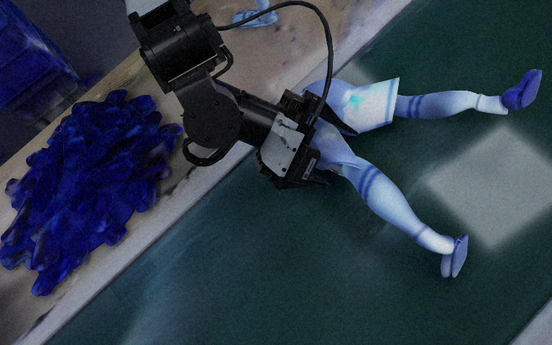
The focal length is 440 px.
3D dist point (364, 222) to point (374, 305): 10.7 cm.
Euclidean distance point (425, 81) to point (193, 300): 45.3 cm.
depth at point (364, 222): 57.4 cm.
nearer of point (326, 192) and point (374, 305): Point (374, 305).
